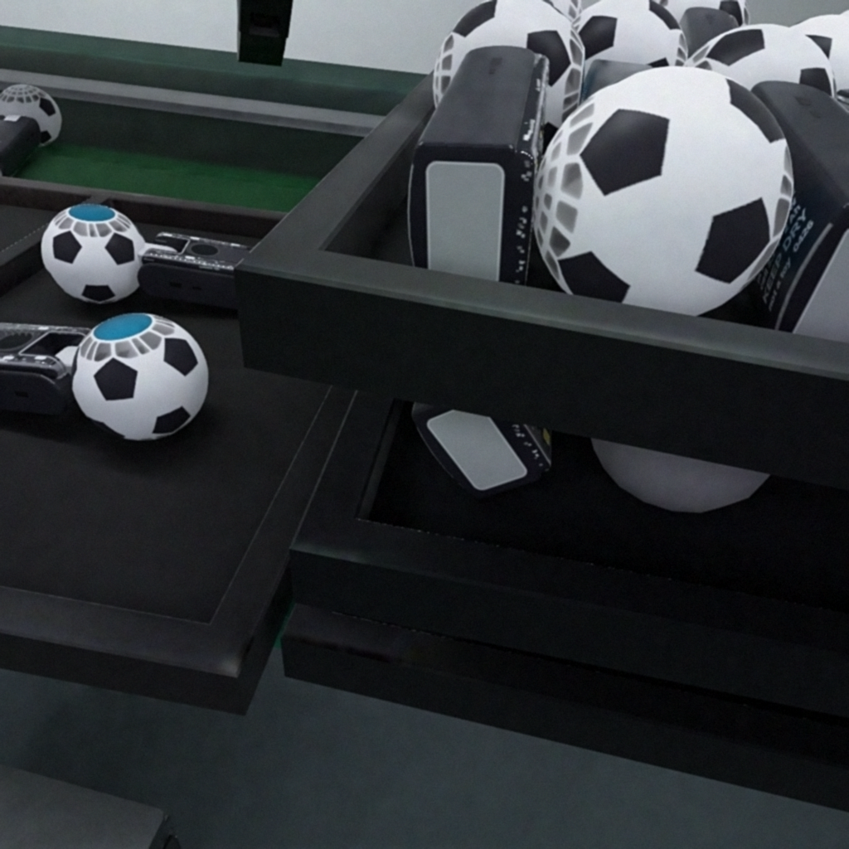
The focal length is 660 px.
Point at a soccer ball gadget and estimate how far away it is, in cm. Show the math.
Location: (671, 195)
Opposite edges: (540, 164), (790, 208)
Size in pixels = sqrt((790 - 540)**2 + (208 - 164)**2) = 254 px
Physical size ~ 6.1 cm
Distance from the camera = focal length * physical size / size in pixels = 660 * 6.1 / 254 = 15.9 cm
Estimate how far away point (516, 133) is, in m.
0.172
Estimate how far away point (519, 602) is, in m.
0.185
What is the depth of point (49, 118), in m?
0.760
